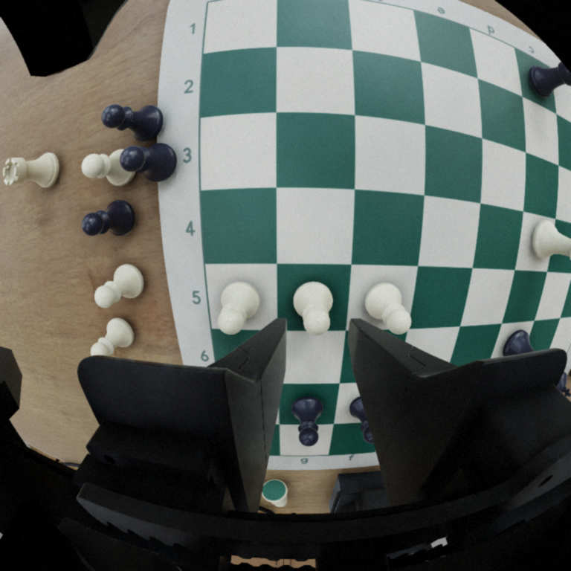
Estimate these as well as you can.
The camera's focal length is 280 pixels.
[INFO] the white pawn seen at (316, 298) observed depth: 13.4 cm
[INFO] the white chessman seen at (28, 172) distance to camera: 10.4 cm
[INFO] the spot at (521, 378) vs the dark blue pawn seen at (309, 407) nearer: the spot at (521, 378)
[INFO] the spot at (235, 88) camera distance: 11.3 cm
[INFO] distance from the white chessman seen at (28, 172) to the dark blue pawn seen at (309, 407): 22.4 cm
[INFO] depth of the spot at (270, 333): 8.9 cm
